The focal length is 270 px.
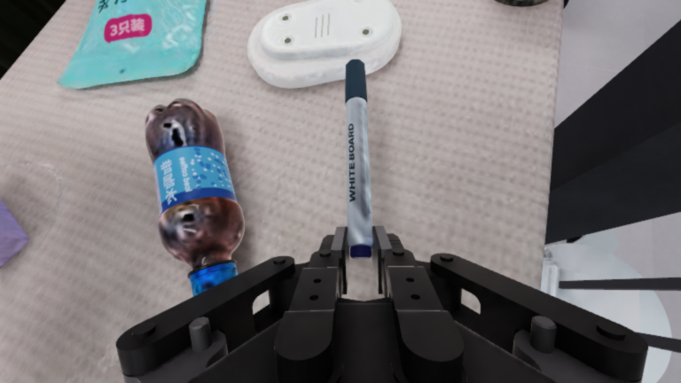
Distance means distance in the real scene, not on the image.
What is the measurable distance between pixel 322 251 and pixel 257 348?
0.052 metres

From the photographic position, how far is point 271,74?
0.254 meters

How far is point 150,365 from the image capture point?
0.067 meters

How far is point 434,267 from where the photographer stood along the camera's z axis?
0.336ft

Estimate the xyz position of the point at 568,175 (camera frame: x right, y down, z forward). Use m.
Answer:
(0.348, -0.024, 0.406)

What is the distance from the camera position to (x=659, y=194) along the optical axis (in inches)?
14.00

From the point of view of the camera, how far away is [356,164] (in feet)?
0.526

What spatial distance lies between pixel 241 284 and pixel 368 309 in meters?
0.045

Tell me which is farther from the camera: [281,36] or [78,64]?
[78,64]

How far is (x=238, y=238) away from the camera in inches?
7.53

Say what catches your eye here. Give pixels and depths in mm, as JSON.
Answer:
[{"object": "brown cola bottle", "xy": [180, 158], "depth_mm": 188}, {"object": "white marker", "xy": [363, 241], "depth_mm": 143}]

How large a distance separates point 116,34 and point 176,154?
22.9cm

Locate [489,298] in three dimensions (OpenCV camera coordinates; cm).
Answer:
(4.7, 3.3, 8.3)

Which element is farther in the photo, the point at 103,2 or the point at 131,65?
the point at 103,2

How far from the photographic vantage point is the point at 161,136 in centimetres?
19.4

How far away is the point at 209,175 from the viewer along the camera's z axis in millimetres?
191

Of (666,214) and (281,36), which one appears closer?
(281,36)

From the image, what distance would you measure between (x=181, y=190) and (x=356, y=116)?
12.7 centimetres
